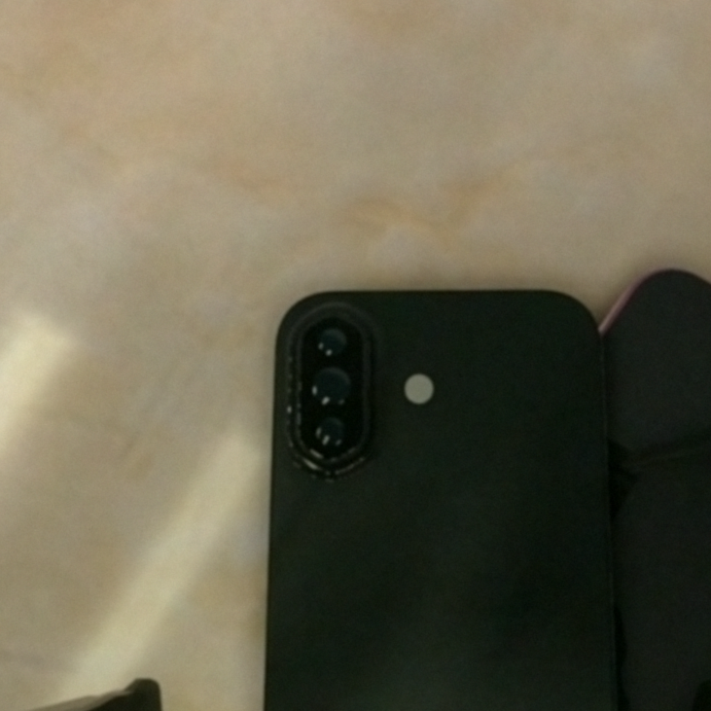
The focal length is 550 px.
Depth of the spot at pixel (323, 324) from the viewer?
A. 119 mm
B. 63 mm
C. 33 mm
D. 18 mm
A. 119 mm
How far from the camera would you say the spot at pixel (77, 632) is?
A. 125 mm
B. 65 mm
A. 125 mm
From where this photo was taken, how far away is the spot at pixel (271, 364)?
A. 134 mm
B. 66 mm
C. 273 mm
A. 134 mm
I'd like to know the distance between the spot at pixel (323, 324) and the spot at pixel (164, 19).
A. 93 mm
B. 369 mm
C. 186 mm
A. 93 mm
